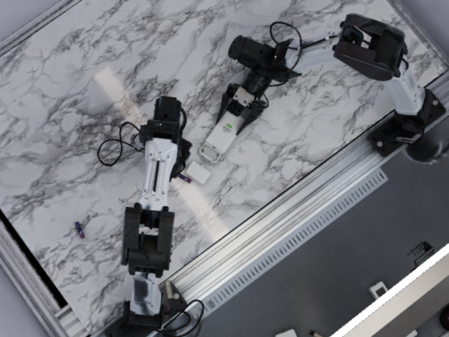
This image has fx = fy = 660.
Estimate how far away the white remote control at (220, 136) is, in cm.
160.7
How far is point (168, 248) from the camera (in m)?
1.195
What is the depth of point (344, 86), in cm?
165.4
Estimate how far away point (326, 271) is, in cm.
158.6
